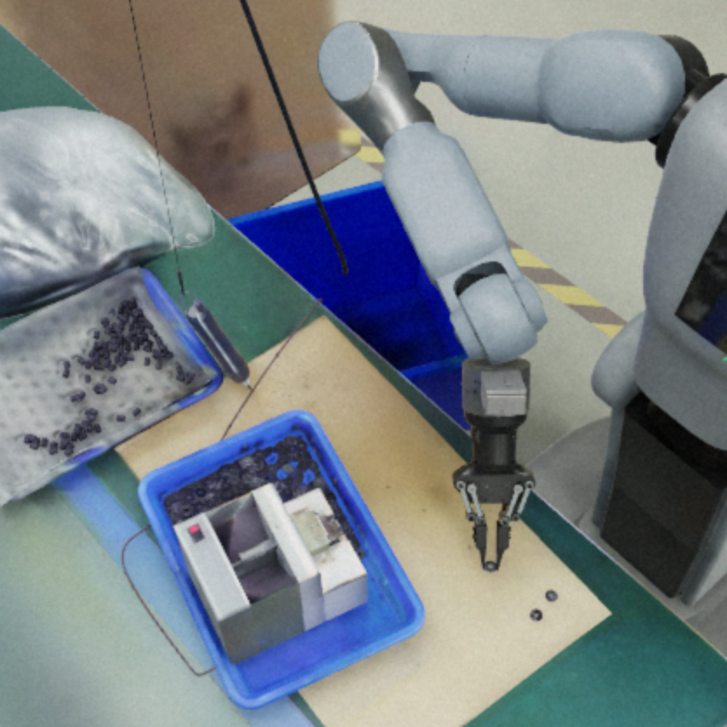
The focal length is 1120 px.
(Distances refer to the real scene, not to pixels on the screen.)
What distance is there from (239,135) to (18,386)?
1.460 meters

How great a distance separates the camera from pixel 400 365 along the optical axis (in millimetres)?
2443

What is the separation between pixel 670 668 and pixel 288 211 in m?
1.264

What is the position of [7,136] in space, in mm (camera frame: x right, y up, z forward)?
(-534, 339, 1677)

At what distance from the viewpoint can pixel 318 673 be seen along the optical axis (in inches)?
49.42

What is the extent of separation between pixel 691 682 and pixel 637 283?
141.2cm

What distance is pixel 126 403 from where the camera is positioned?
149.0 cm

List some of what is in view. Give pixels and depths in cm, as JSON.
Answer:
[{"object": "silver-grey bag", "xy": [25, 234], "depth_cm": 157.6}]

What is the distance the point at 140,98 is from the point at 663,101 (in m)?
2.032

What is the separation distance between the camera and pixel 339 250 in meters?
1.274

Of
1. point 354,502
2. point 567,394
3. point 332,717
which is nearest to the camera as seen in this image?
point 332,717

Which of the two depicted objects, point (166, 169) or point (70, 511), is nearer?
point (70, 511)

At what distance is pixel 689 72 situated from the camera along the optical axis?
1.131 meters

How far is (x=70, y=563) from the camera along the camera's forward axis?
1366 mm

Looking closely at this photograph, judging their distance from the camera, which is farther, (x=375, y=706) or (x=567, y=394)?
(x=567, y=394)

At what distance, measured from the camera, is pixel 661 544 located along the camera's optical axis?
1.665 meters

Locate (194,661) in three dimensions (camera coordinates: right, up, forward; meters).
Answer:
(-0.199, -0.351, 1.298)

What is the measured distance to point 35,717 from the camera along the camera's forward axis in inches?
49.56
